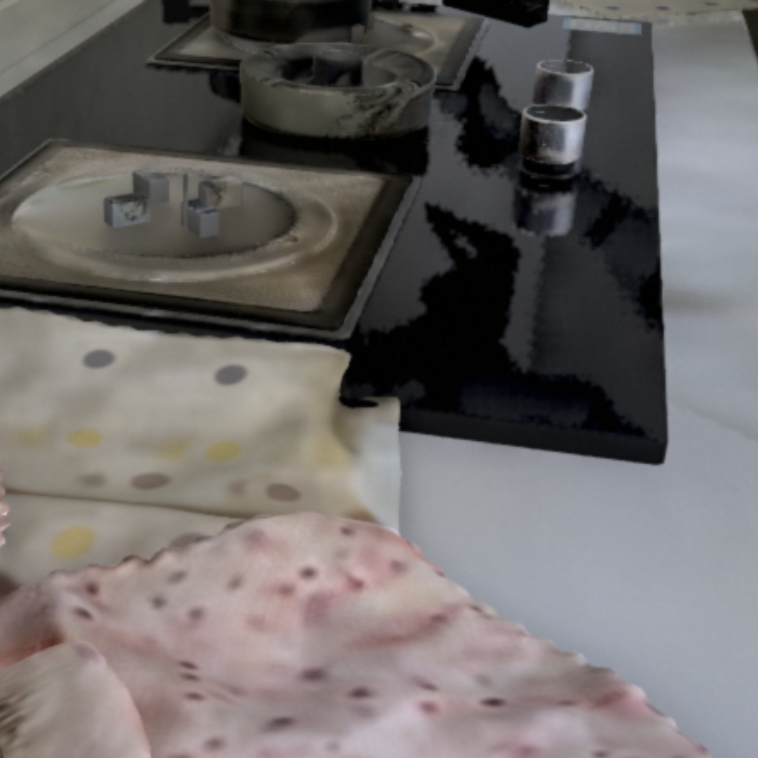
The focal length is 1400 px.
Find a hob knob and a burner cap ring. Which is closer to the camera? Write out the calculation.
Hob knob: pixel (548, 141), depth ≈ 80.6 cm
Burner cap ring: pixel (296, 79), depth ≈ 93.3 cm
Depths: 80.6 < 93.3
Closer: hob knob
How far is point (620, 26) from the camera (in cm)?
117.5
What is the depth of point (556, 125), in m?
0.801
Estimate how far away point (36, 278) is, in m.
0.653
